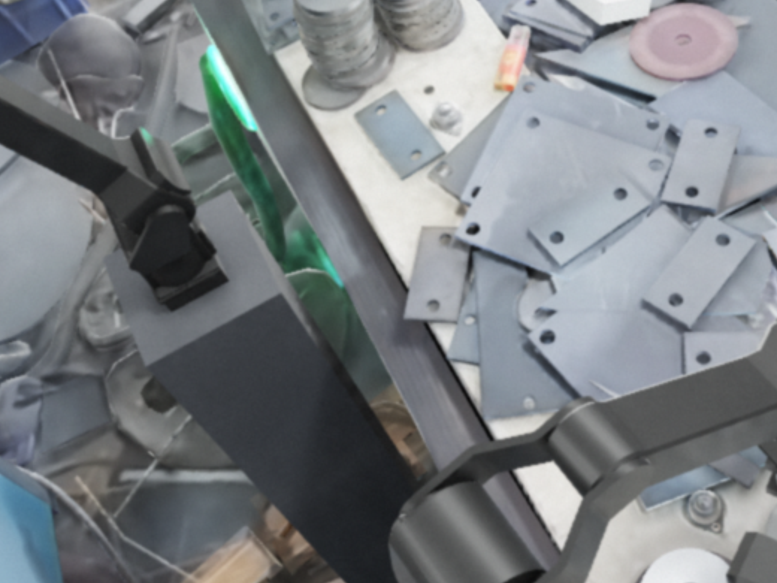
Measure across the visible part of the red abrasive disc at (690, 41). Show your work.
Actual size ~ 10.5 cm
Opposite edges: (629, 41), (737, 41)
Size in pixels = 737 - 629 = 108 px
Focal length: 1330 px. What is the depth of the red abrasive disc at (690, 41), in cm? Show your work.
Depth = focal length * actual size / size in pixels = 1330 * 10.5 / 108 = 129.3 cm
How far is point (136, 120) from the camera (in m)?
2.50
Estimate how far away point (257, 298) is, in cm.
123.4
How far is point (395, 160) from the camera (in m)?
1.28
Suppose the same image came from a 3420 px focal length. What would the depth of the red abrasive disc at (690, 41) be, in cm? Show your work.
Depth = focal length * actual size / size in pixels = 3420 * 10.5 / 108 = 332.5 cm
